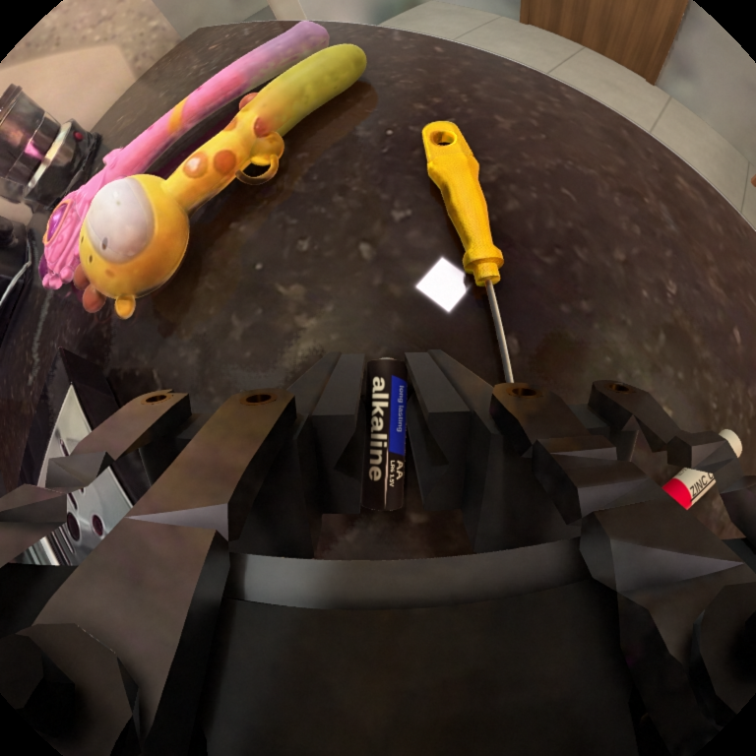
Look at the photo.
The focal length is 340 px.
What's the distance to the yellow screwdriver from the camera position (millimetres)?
111mm

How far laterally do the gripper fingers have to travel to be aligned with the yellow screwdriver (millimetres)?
right: 31mm

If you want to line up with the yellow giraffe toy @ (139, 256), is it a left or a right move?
left

